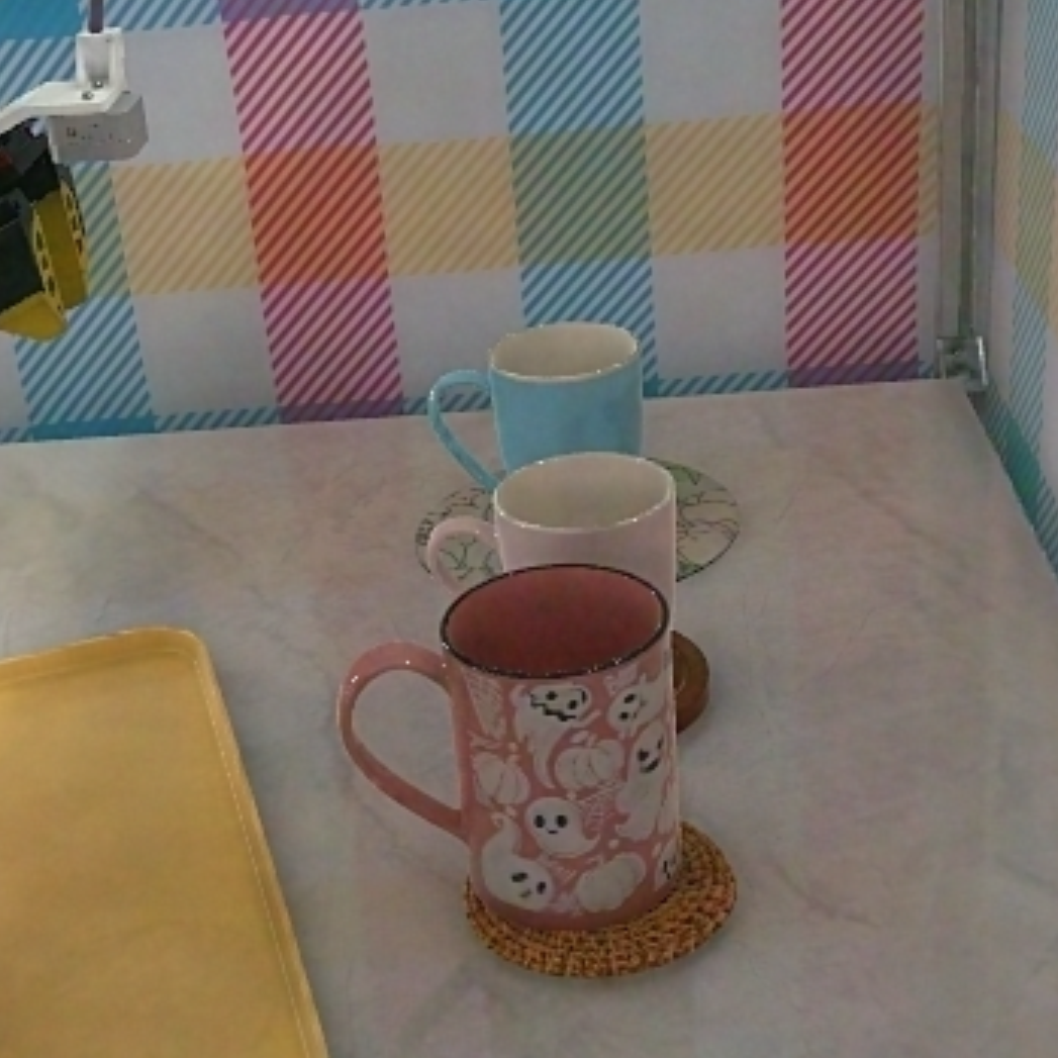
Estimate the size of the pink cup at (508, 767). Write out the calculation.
True span: about 13.7 cm
Edges: (499, 576), (516, 923)
Apparent span = sqrt((516 - 499)^2 + (923 - 576)^2) = 347 px
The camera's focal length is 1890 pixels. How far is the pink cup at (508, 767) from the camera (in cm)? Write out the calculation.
Distance = focal length * true span / apparent span = 1890 * 13.7 / 347 = 74.6 cm
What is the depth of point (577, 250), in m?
1.24
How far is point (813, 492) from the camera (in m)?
1.07
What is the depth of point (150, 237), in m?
1.25
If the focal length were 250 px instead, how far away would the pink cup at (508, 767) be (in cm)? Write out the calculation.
Distance = focal length * true span / apparent span = 250 * 13.7 / 347 = 9.9 cm
